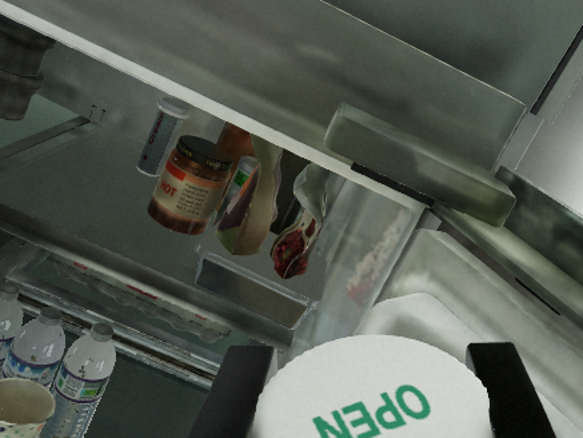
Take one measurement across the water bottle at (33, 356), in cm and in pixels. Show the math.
Physical size ~ 7.5 cm
Edges: (25, 379), (46, 324)
Apparent size = sqrt((46 - 25)**2 + (379 - 324)**2) = 59 px
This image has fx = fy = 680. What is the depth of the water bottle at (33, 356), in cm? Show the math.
Distance from the camera = focal length * physical size / apparent size = 680 * 7.5 / 59 = 86.4 cm
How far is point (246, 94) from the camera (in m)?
0.486
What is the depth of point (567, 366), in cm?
35.0
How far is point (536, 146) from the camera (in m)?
0.949
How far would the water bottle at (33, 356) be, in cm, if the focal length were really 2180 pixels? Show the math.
Distance from the camera = focal length * physical size / apparent size = 2180 * 7.5 / 59 = 277.1 cm
